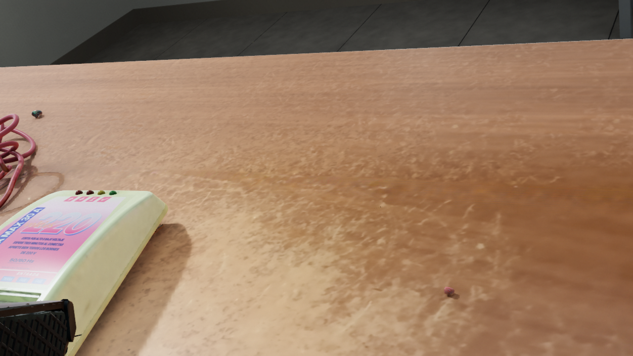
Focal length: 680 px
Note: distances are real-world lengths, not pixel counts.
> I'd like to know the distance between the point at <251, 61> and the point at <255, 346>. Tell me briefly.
332 millimetres or so.
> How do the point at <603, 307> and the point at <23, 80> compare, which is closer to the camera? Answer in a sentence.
That would be the point at <603, 307>.
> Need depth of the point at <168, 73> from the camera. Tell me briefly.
610 millimetres from the camera.
